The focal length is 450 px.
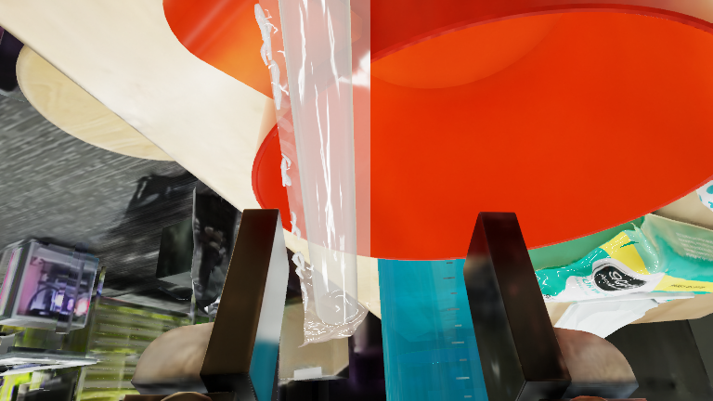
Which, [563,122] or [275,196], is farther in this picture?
[563,122]

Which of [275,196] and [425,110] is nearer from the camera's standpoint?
[275,196]

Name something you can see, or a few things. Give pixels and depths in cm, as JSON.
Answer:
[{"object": "long clear plastic strip", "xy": [322, 146], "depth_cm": 8.4}]

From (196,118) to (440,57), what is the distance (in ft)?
0.421

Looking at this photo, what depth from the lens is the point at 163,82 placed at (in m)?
0.208

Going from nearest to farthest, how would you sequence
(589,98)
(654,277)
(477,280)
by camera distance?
(477,280), (589,98), (654,277)

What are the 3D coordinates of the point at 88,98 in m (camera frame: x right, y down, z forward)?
(-0.422, -0.160, 0.703)

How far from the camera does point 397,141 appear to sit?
211 mm

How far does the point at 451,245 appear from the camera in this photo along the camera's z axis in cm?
20.1

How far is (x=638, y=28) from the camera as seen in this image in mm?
149

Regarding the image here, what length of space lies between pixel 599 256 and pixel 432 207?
24.2cm

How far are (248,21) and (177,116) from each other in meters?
0.166

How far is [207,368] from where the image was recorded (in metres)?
0.068

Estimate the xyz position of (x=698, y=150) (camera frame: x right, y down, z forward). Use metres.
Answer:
(0.106, -0.015, 0.138)

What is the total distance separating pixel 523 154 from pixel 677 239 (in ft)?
0.850

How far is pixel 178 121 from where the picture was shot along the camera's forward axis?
236mm

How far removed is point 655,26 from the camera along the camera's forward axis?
0.463 ft

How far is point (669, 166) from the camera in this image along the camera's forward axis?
0.489 feet
